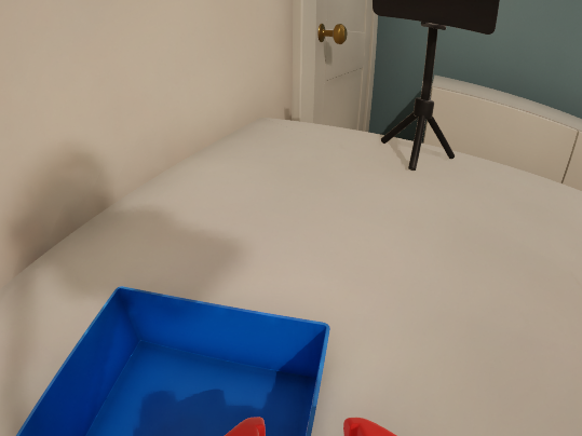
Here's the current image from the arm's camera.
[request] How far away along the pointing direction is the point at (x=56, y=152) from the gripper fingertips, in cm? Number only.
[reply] 16.8
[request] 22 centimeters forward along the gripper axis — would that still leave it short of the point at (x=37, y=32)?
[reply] no
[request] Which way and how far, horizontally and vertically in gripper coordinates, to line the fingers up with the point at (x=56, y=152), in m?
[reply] left by 0.193 / up by 0.127
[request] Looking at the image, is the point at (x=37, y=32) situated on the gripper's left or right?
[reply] left
